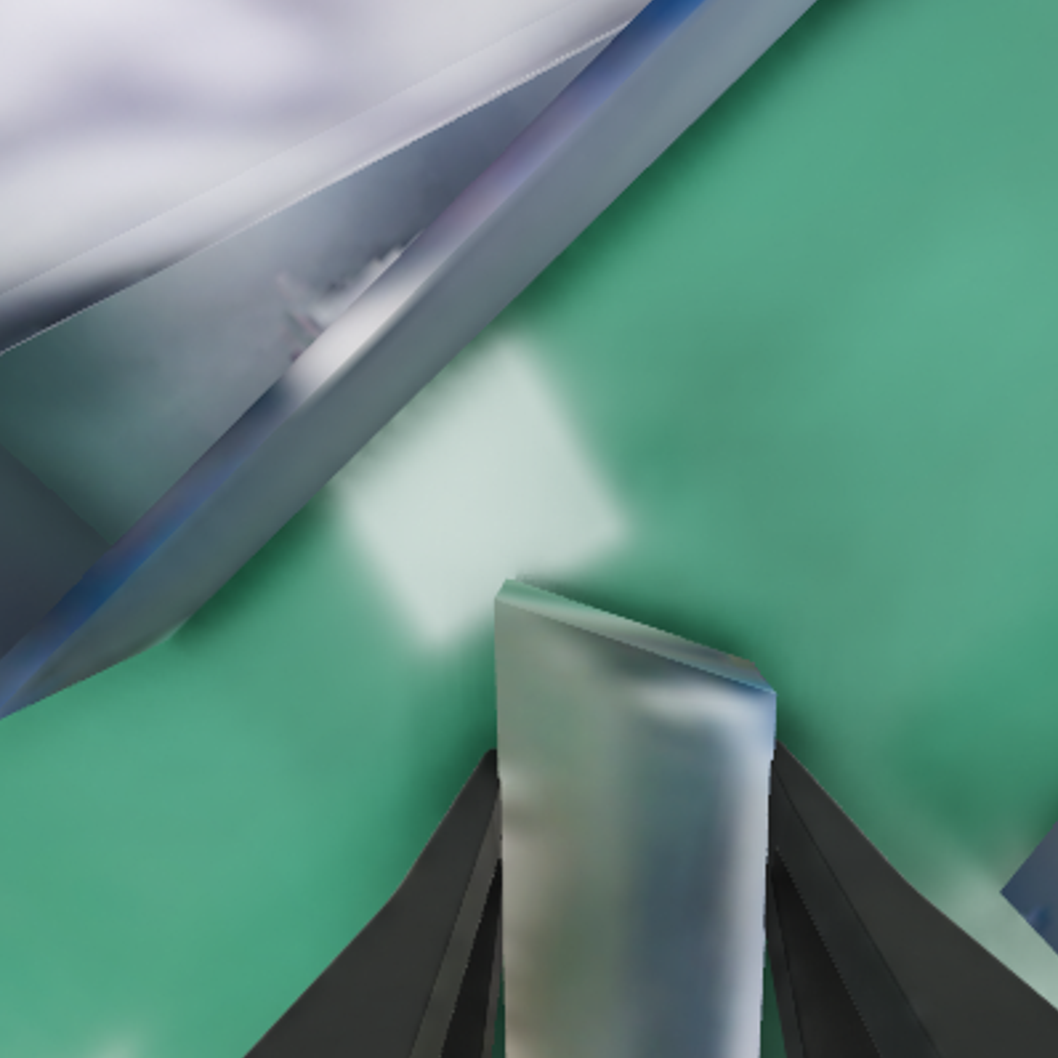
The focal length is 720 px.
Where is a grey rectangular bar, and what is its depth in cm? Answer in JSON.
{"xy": [655, 721], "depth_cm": 9.8}
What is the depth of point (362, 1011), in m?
0.062
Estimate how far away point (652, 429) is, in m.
0.109
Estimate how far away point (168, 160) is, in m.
0.068
